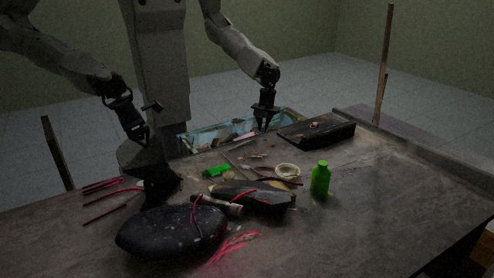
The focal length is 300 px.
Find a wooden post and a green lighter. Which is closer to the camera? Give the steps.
Wooden post: at (381, 78), depth ≈ 96.3 cm
Green lighter: at (211, 171), depth ≈ 83.4 cm
Depths: 83.4 < 96.3
Answer: green lighter
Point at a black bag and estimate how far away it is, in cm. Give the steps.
Pixel: (148, 229)
Opposite edges: (115, 243), (227, 221)
Size in pixels = sqrt((227 - 115)^2 + (243 - 221)^2) = 114 px
Actual size ≈ 22.7 cm
Distance from the camera = focal length * actual size / size in pixels = 300 * 22.7 / 114 = 59.7 cm
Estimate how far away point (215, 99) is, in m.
3.073
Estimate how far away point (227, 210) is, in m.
0.692
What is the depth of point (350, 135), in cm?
100.8
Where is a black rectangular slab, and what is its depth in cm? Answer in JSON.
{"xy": [316, 139], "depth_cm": 92.9}
